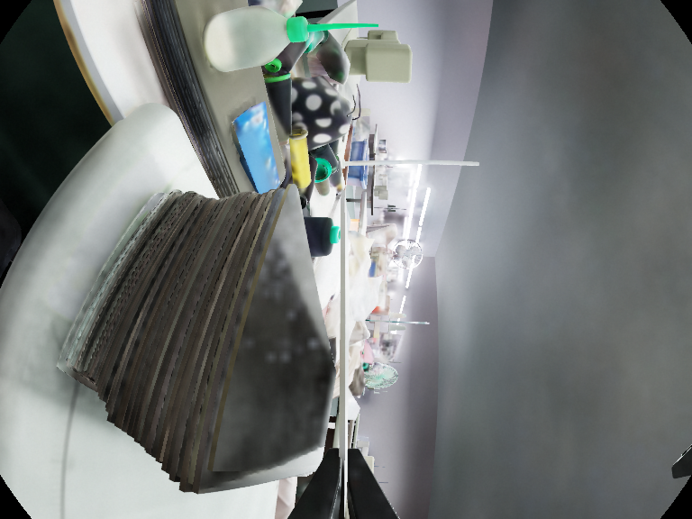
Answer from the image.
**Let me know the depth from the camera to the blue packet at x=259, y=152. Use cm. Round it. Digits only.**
32

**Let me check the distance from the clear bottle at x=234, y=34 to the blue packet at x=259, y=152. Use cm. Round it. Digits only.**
16

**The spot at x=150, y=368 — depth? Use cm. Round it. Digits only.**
9

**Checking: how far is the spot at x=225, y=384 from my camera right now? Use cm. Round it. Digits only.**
8

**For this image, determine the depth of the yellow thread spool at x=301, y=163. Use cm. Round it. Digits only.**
46

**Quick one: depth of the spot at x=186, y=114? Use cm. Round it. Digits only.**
21

